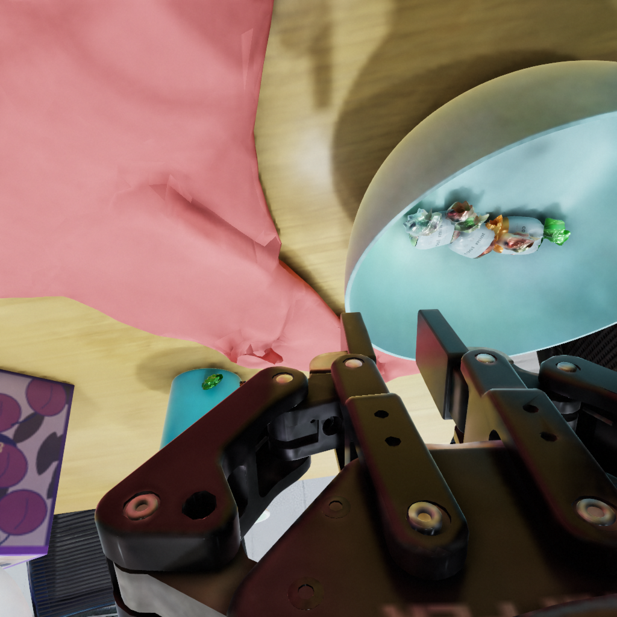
the mint at pixel (475, 247) distance to camera: 27.1 cm.
camera distance the spot at pixel (185, 309) minus the spot at pixel (274, 492): 14.6 cm.
depth to the spot at pixel (410, 521): 6.9 cm.
the spot at pixel (334, 420) z distance from camera: 12.6 cm.
